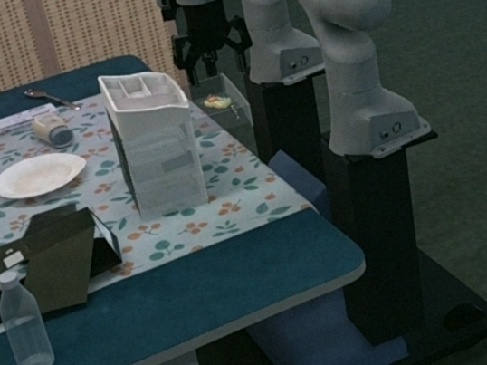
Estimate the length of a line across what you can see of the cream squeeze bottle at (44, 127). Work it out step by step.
Physical span: about 6.8 cm
Endpoints: (37, 135), (56, 116)
Span in pixels = sqrt((56 - 37)^2 + (135 - 116)^2) = 27 px
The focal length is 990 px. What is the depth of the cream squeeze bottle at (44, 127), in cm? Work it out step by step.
Depth = focal length * physical span / span in pixels = 990 * 6.8 / 27 = 249.3 cm
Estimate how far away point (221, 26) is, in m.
1.794
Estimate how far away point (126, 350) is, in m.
1.617
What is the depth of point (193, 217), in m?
1.972
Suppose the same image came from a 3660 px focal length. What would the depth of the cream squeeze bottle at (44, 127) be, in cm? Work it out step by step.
Depth = focal length * physical span / span in pixels = 3660 * 6.8 / 27 = 921.8 cm
